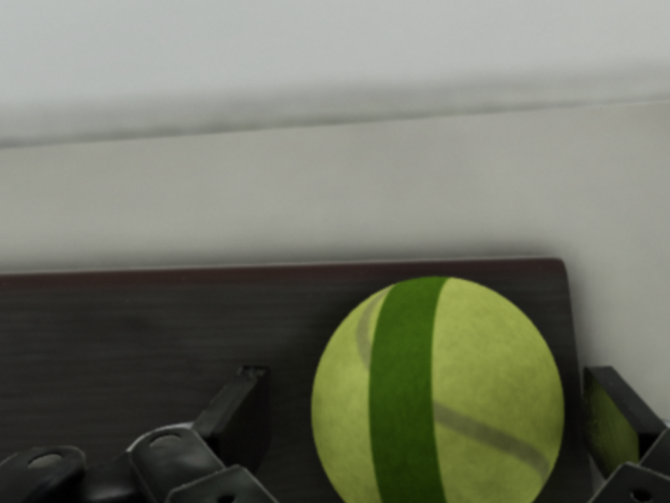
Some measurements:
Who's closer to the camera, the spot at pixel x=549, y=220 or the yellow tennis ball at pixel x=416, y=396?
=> yellow tennis ball at pixel x=416, y=396
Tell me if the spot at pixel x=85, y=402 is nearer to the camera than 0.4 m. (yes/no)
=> yes
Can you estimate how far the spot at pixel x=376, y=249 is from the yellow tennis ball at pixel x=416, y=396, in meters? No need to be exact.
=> 0.08
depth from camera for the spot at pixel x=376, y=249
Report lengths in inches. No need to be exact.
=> 8
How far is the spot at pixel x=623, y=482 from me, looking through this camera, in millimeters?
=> 80
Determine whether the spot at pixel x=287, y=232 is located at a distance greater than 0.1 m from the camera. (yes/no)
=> yes
